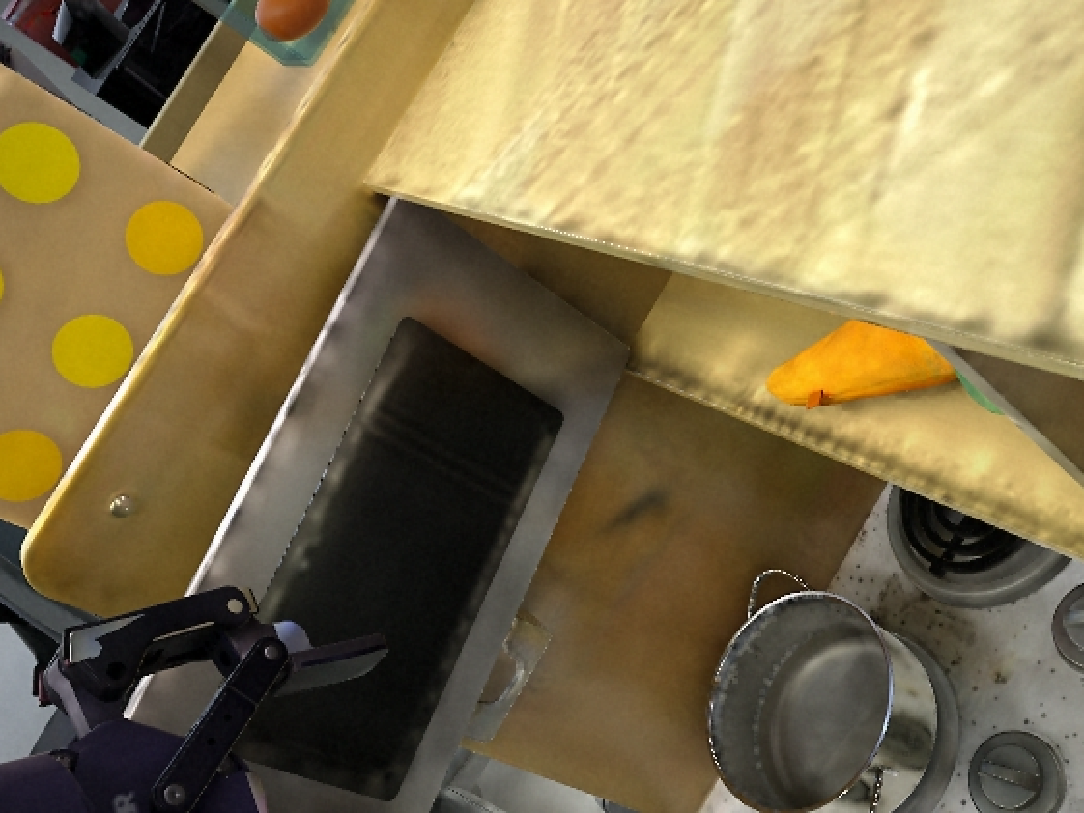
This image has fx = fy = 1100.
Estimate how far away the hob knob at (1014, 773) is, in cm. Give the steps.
Actual span ≈ 3.4 cm
Edge pixels: (989, 799), (1033, 755)
Apparent span = √((1033 − 989)² + (799 − 755)²) = 62 px
Depth = focal length × actual span / apparent span = 1100 × 3.4 / 62 = 60.3 cm
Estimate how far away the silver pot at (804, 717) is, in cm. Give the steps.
Actual span ≈ 13.5 cm
Edge pixels: (717, 665), (929, 760)
Apparent span = √((929 − 717)² + (760 − 665)²) = 232 px
Depth = focal length × actual span / apparent span = 1100 × 13.5 / 232 = 64.0 cm
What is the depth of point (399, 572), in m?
0.516
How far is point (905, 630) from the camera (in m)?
0.690
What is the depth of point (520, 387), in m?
0.550
